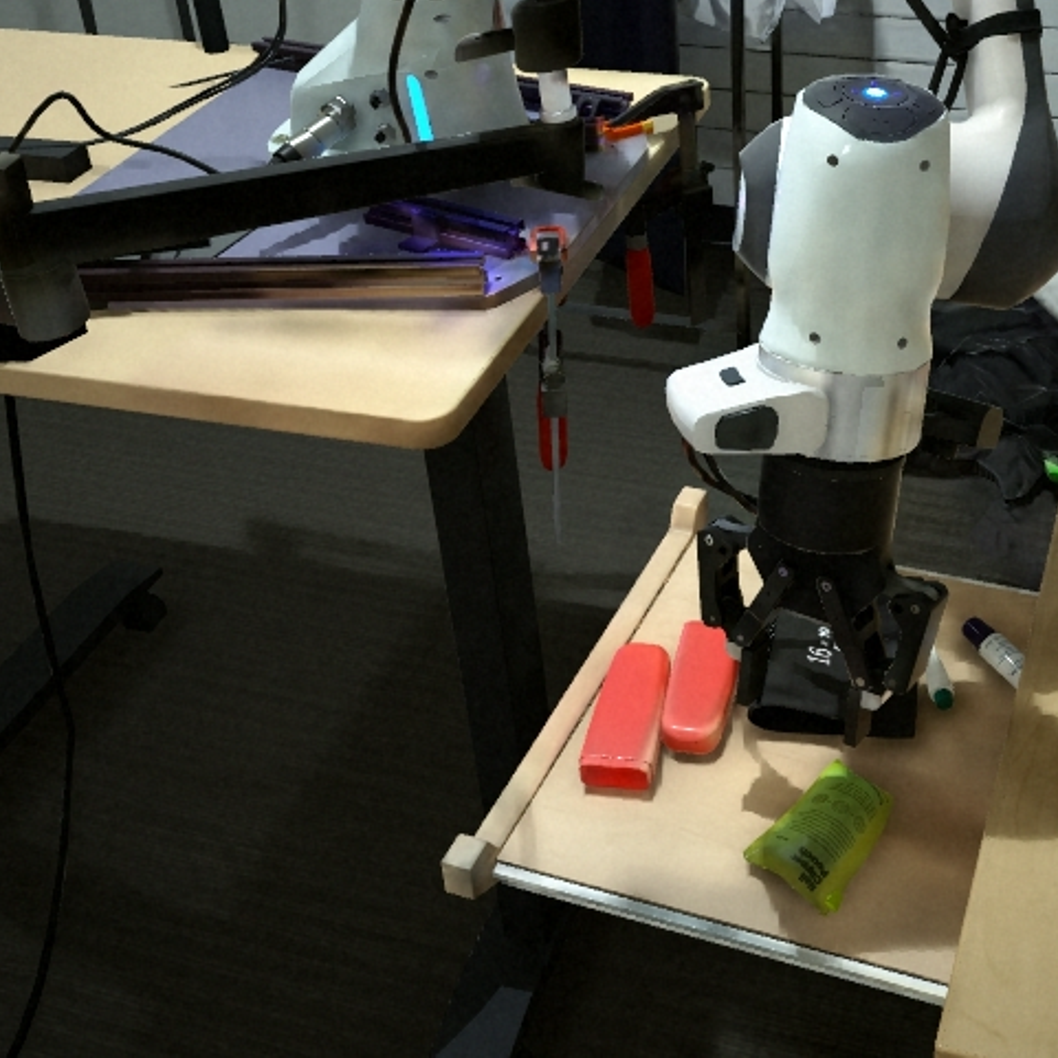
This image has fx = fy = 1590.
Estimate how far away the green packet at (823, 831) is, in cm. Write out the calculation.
True size ≈ 5.0 cm
Opposite edges: (791, 808), (864, 861)
Apparent size = √((864 - 791)² + (861 - 808)²) = 90 px
Distance from the camera = focal length · true size / apparent size = 1590 · 5.0 / 90 = 88.3 cm
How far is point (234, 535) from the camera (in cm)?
237.6
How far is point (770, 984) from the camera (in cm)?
165.2
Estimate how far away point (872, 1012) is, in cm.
161.7
